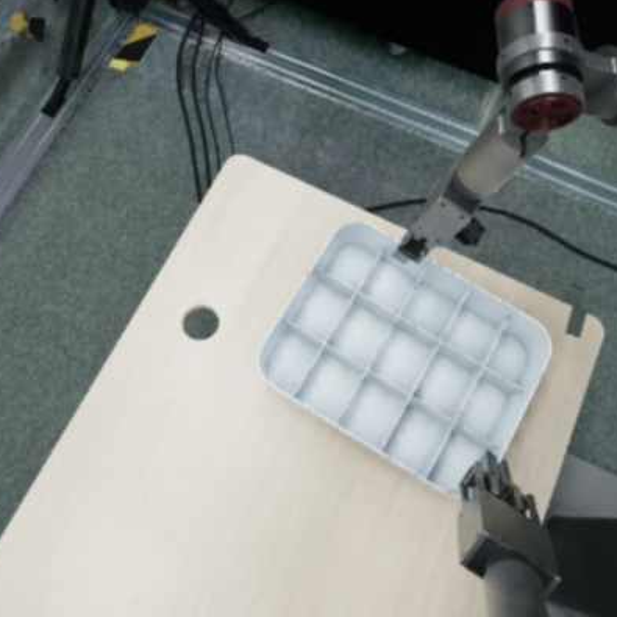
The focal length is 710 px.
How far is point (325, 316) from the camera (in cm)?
93.8
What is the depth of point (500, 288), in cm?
101.3
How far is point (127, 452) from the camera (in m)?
0.891
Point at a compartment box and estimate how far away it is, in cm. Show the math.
Pixel: (428, 355)
Opposite edges: (296, 288), (518, 424)
Apparent span = sqrt((518 - 296)^2 + (424 - 288)^2) = 260 px
Real span ≈ 32.1 cm
Depth = focal length * real span / apparent span = 710 * 32.1 / 260 = 87.7 cm
